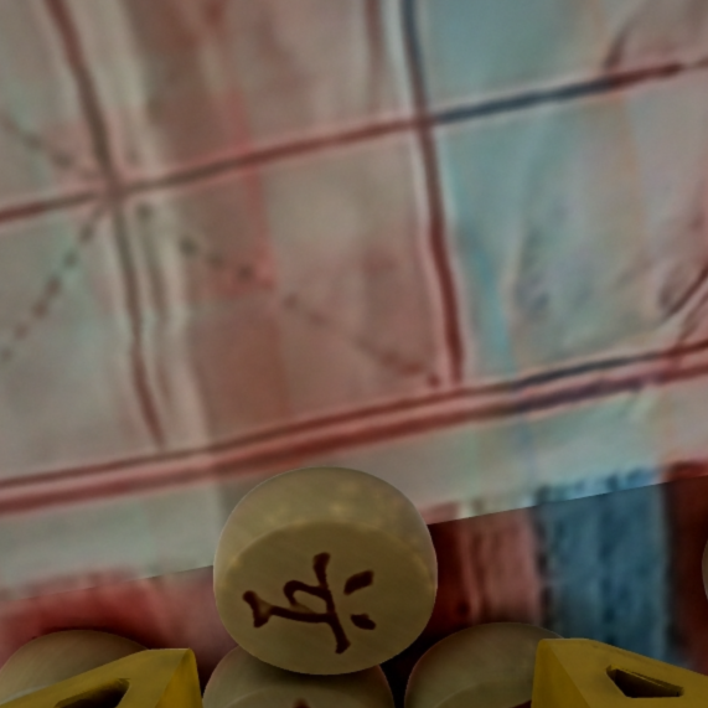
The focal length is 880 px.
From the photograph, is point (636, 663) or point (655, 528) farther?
point (655, 528)

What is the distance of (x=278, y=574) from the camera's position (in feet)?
0.319

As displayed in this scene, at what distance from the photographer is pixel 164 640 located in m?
0.116

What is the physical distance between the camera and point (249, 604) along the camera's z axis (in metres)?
0.099

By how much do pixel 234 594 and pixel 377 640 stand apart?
0.060 feet

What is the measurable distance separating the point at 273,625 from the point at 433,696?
0.024 m

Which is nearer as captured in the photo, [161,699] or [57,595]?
[161,699]

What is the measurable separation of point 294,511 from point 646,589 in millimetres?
50

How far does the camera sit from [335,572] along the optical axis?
97 mm

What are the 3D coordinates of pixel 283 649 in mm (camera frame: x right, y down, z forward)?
(-8, 35, 103)

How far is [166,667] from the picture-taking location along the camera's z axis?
8.3 cm

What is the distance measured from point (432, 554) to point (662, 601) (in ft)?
0.119

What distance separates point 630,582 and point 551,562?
0.011m

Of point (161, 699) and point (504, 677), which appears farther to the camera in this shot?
point (504, 677)

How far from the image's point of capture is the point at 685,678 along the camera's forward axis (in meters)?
0.078

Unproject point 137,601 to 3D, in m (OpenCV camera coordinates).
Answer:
(-0.028, 0.033, 0.113)

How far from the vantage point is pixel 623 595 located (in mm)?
114

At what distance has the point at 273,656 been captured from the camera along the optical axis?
104mm

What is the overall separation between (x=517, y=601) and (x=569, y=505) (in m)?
0.016

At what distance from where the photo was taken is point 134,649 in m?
0.113

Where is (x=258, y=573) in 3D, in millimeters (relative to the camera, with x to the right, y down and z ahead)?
(-11, 25, 97)
